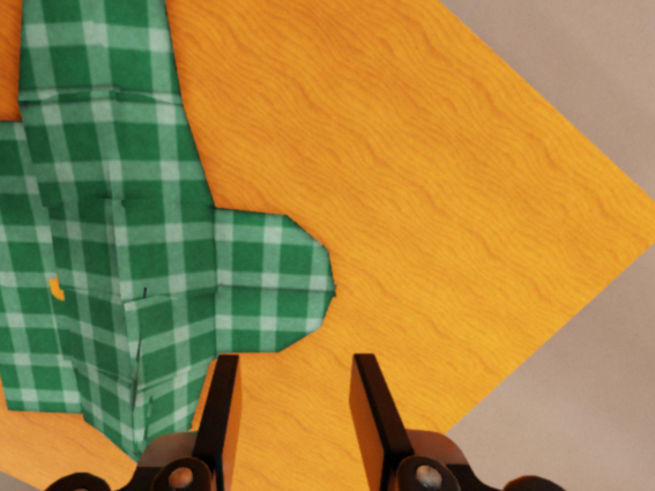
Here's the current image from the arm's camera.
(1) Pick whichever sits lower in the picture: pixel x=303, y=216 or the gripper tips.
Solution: The gripper tips
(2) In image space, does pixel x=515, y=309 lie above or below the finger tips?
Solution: Above
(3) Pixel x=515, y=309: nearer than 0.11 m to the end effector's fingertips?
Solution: No
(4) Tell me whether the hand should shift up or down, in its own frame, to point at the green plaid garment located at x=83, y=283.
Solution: Down
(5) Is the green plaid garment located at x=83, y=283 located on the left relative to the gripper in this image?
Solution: Yes
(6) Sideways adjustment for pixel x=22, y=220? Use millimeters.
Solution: 212 mm to the left
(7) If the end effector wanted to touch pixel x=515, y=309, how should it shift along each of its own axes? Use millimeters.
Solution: 202 mm to the right, 70 mm down and 179 mm forward
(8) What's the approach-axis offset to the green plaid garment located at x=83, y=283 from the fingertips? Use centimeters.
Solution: 15.8 cm
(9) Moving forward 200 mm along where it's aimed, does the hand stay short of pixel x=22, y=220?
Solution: No
